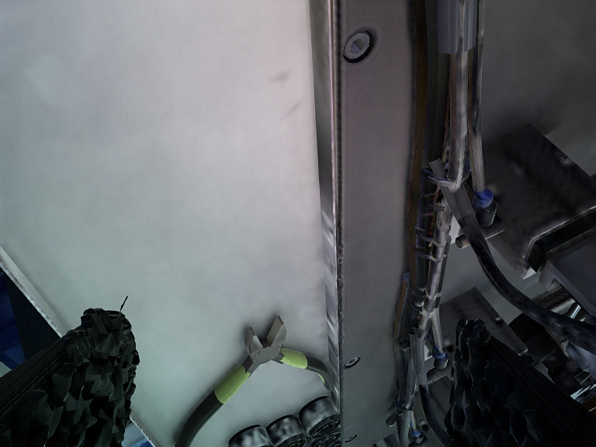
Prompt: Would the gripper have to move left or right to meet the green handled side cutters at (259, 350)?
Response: Left!

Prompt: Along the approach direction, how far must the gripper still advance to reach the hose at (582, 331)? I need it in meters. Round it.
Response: It's 0.12 meters.

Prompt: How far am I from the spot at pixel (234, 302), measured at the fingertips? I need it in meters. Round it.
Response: Estimated at 0.26 meters.

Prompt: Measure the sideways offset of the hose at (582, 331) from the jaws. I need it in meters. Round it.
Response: Just about 0.12 meters right.

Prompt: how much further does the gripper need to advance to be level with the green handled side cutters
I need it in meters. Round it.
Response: It's 0.21 meters.

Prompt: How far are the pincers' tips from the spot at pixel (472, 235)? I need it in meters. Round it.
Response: The spot at pixel (472, 235) is 0.22 meters away.

